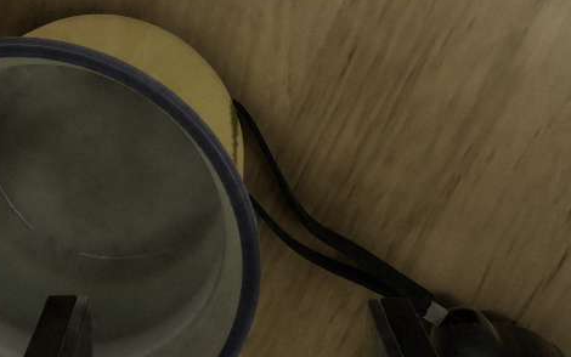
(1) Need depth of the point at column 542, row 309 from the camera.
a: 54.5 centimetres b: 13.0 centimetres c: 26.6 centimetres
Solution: c
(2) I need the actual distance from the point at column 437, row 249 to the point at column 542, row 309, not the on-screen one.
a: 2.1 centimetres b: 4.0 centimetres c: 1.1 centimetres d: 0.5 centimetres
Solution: b
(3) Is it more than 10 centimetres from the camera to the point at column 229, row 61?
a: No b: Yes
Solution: b
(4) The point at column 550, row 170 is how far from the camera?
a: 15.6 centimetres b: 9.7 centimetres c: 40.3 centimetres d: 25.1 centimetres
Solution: d
